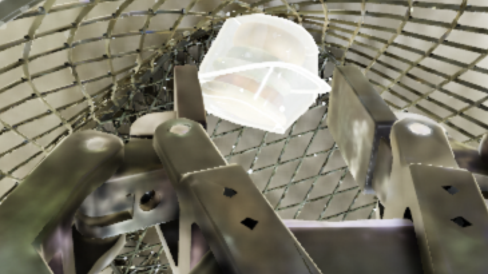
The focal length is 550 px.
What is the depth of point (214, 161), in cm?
11.3
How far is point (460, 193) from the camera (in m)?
0.10
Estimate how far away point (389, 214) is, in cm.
12.1
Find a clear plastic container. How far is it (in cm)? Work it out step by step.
Location: (257, 50)
Edge pixels: (204, 56), (330, 85)
Apparent size = sqrt((330 - 204)^2 + (85 - 56)^2) = 129 px
True size: about 3.9 cm
Distance from the camera = focal length * true size / apparent size = 550 * 3.9 / 129 = 16.6 cm
